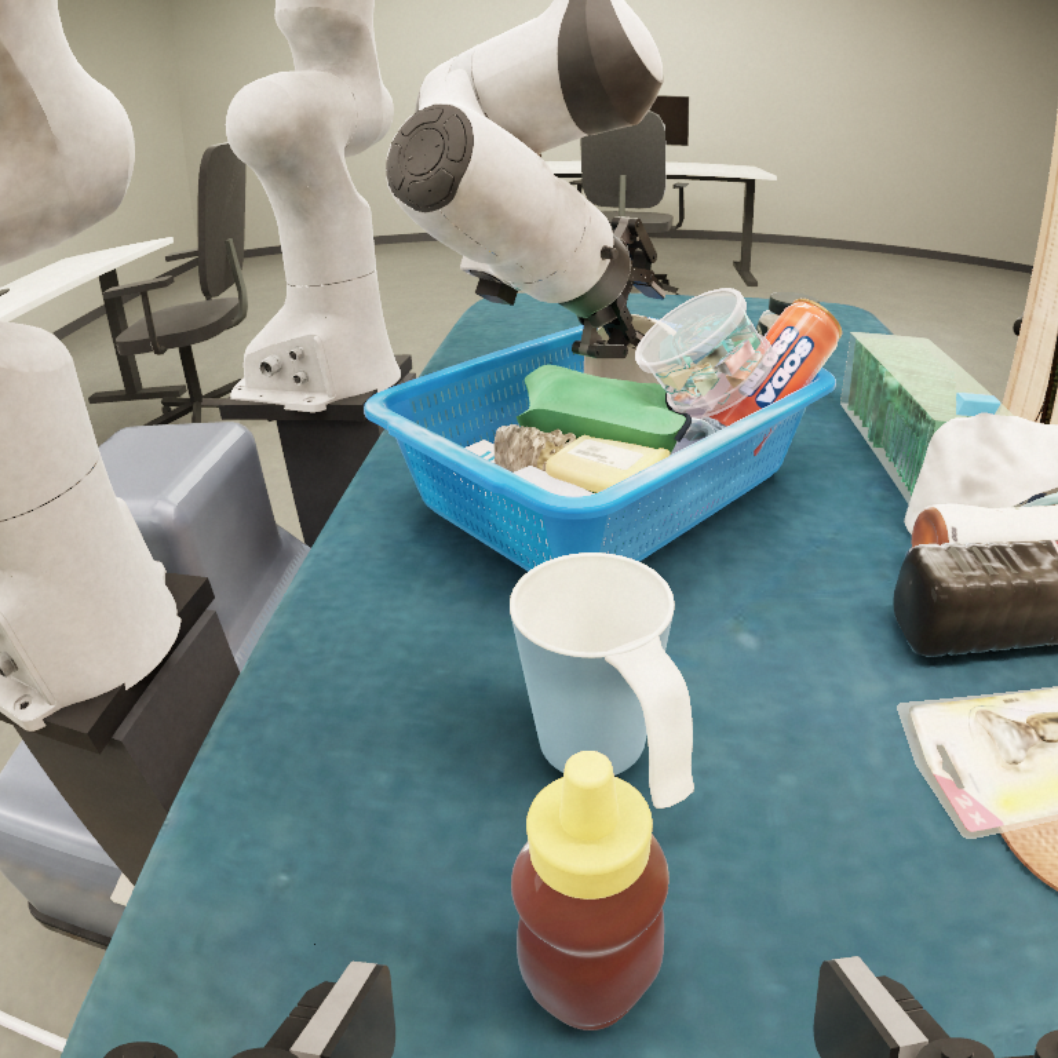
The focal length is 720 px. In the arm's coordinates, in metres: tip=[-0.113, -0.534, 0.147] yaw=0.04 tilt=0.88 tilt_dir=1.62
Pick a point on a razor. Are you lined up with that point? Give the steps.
Razor: at (984, 772)
Where the gripper would land, going straight down: below the image
Gap right in the image ≈ 0.229 m
Gap up in the image ≈ 0.176 m
Image right, in the arm's axes = (cos(yaw), sin(yaw)) = (cos(0.04), sin(0.04)) = (0.999, 0.040)
Image up, in the arm's axes = (-sin(yaw), cos(yaw)) = (-0.040, 0.999)
Move = gap right × image right + gap up × image up = 0.229 × (0.999, 0.040) + 0.176 × (-0.040, 0.999) = (0.222, 0.185) m
Goal = tip + move = (-0.113, -0.534) + (0.222, 0.185) = (0.109, -0.349) m
Length of the move = √(0.222² + 0.185²) = 0.289 m
Lined up (within 0.02 m)? 0.289 ≥ 0.02, so no
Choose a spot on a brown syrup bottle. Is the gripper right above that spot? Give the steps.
Brown syrup bottle: at (586, 951)
Where the gripper would land, going straight down: below the image
Gap right in the image ≈ -0.005 m
Gap up in the image ≈ 0.048 m
Image right, in the arm's axes = (cos(yaw), sin(yaw)) = (cos(0.04), sin(0.04)) = (0.999, 0.040)
Image up, in the arm's axes = (-sin(yaw), cos(yaw)) = (-0.040, 0.999)
Move = gap right × image right + gap up × image up = -0.005 × (0.999, 0.040) + 0.048 × (-0.040, 0.999) = (-0.007, 0.048) m
Goal = tip + move = (-0.113, -0.534) + (-0.007, 0.048) = (-0.120, -0.486) m
Length of the move = √((-0.007)² + 0.048²) = 0.049 m
Lined up (within 0.02 m)? 0.049 ≥ 0.02, so no
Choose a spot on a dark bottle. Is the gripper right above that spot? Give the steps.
Dark bottle: at (941, 604)
Where the gripper would land, going straight down: below the image
Gap right in the image ≈ 0.222 m
Gap up in the image ≈ 0.276 m
Image right, in the arm's axes = (cos(yaw), sin(yaw)) = (cos(0.04), sin(0.04)) = (0.999, 0.040)
Image up, in the arm's axes = (-sin(yaw), cos(yaw)) = (-0.040, 0.999)
Move = gap right × image right + gap up × image up = 0.222 × (0.999, 0.040) + 0.276 × (-0.040, 0.999) = (0.211, 0.285) m
Goal = tip + move = (-0.113, -0.534) + (0.211, 0.285) = (0.098, -0.249) m
Length of the move = √(0.211² + 0.285²) = 0.355 m
Lined up (within 0.02 m)? 0.355 ≥ 0.02, so no
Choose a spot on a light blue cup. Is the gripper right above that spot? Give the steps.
Light blue cup: at (617, 644)
Where the gripper would land, going straight down: below the image
Gap right in the image ≈ 0.012 m
Gap up in the image ≈ 0.252 m
Image right, in the arm's axes = (cos(yaw), sin(yaw)) = (cos(0.04), sin(0.04)) = (0.999, 0.040)
Image up, in the arm's axes = (-sin(yaw), cos(yaw)) = (-0.040, 0.999)
Move = gap right × image right + gap up × image up = 0.012 × (0.999, 0.040) + 0.252 × (-0.040, 0.999) = (0.002, 0.252) m
Goal = tip + move = (-0.113, -0.534) + (0.002, 0.252) = (-0.111, -0.282) m
Length of the move = √(0.002² + 0.252²) = 0.252 m
Lined up (within 0.02 m)? 0.252 ≥ 0.02, so no
